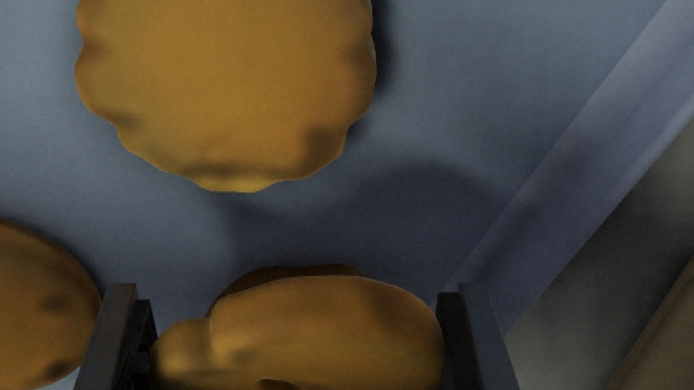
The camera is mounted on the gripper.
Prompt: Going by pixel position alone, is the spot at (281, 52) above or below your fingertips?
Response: above

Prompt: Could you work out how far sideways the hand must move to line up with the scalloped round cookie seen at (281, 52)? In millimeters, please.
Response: 2 to the left

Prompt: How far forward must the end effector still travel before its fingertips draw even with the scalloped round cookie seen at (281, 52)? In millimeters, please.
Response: 21

